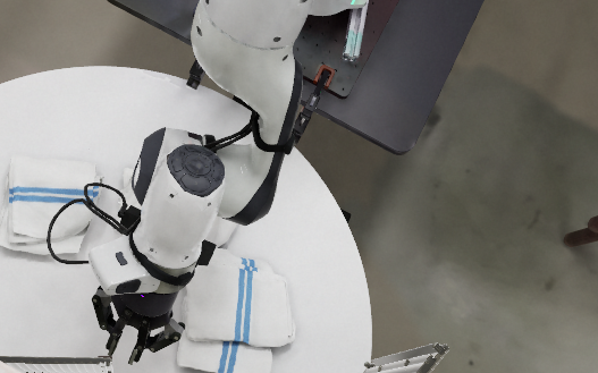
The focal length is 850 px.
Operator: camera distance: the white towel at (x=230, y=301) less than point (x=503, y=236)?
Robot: yes
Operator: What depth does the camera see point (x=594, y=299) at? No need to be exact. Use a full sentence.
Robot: In this image, the depth of point (x=594, y=299) is roughly 2.4 m.
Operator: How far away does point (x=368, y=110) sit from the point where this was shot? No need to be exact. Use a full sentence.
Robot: From the lens, point (x=368, y=110) is about 1.5 m away.
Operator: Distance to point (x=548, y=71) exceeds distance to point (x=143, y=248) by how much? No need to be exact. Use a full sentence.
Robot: Along the depth axis, point (x=548, y=71) lies beyond point (x=143, y=248) by 1.6 m.
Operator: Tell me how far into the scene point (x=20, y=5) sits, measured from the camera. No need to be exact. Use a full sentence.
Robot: Point (x=20, y=5) is at a depth of 2.3 m.
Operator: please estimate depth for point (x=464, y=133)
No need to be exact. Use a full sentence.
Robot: The camera is separated from point (x=464, y=133) by 2.5 m.
